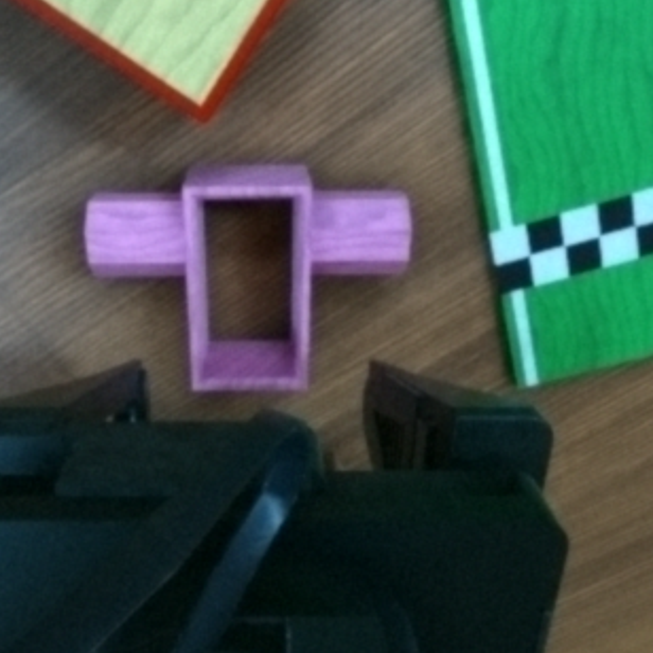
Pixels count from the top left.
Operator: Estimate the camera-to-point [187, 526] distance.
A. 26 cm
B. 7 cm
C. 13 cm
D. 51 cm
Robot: B
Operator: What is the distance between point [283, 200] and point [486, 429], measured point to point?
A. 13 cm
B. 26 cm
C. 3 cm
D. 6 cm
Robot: A
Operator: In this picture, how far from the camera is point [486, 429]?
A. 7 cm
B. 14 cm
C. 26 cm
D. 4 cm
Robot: B
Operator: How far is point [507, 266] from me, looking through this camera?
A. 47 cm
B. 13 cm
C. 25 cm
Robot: C
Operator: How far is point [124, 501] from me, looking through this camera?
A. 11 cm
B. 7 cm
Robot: A
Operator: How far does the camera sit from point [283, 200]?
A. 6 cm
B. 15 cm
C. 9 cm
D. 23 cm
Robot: D
